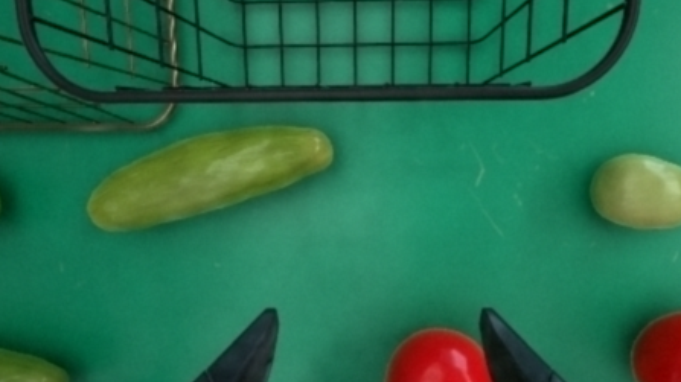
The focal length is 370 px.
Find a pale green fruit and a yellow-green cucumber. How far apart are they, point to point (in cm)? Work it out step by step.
Pale green fruit: at (642, 203), depth: about 21.1 cm
Yellow-green cucumber: at (220, 180), depth: about 21.6 cm
Offset across the image: about 24.6 cm
Depth offset = 21.6 - 21.1 = 0.5 cm
Straight-line distance = sqrt(offset across the image^2 + depth offset^2) = sqrt(24.6^2 + 0.5^2) = 24.6 cm
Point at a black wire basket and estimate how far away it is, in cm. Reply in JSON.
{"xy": [226, 96], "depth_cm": 13.4}
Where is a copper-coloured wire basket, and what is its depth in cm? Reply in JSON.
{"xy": [124, 127], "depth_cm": 25.7}
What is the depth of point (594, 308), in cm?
26.3
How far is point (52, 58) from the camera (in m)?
0.258
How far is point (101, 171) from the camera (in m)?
0.267
